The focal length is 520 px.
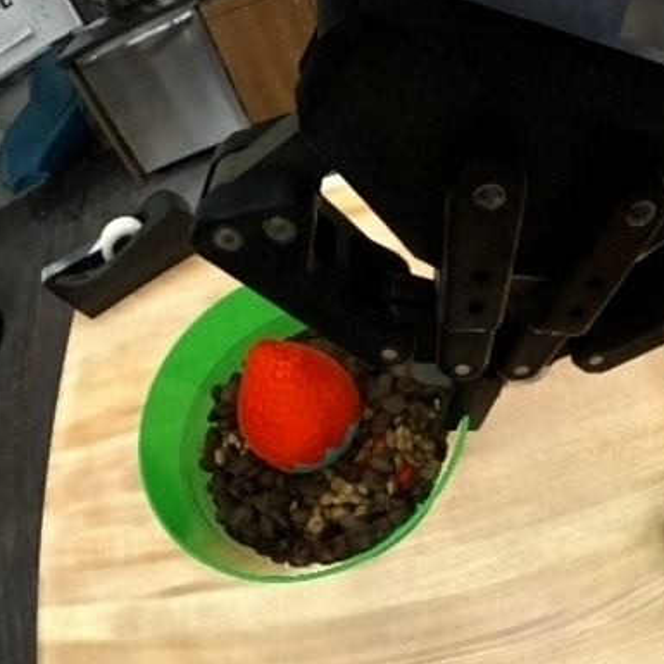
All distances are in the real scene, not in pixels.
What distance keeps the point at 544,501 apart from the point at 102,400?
349 millimetres

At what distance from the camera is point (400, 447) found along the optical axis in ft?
0.581

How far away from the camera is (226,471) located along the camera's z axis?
19.6 cm

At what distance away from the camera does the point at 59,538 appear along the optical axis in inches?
13.45

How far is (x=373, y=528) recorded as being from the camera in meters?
0.164

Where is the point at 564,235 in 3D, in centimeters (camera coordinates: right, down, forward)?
(4.2, -1.8, 8.6)

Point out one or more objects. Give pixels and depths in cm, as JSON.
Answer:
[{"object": "black tape dispenser", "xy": [142, 256], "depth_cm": 45.4}, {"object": "green bowl", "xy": [195, 526], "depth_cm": 16.8}]

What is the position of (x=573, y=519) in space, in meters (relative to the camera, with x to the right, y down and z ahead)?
(0.137, 0.103, 0.257)

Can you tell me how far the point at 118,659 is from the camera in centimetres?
27.5

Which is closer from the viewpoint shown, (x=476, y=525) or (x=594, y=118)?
(x=594, y=118)

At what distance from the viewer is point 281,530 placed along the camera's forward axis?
0.176 meters

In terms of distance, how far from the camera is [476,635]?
236 millimetres

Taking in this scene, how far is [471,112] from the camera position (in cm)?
6.8

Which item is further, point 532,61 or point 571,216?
point 571,216

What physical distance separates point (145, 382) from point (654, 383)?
379 millimetres

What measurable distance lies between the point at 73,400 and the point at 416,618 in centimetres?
34.0

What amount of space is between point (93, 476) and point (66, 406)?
88mm

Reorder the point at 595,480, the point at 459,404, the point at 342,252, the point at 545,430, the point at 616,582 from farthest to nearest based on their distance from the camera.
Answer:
the point at 545,430
the point at 595,480
the point at 616,582
the point at 459,404
the point at 342,252
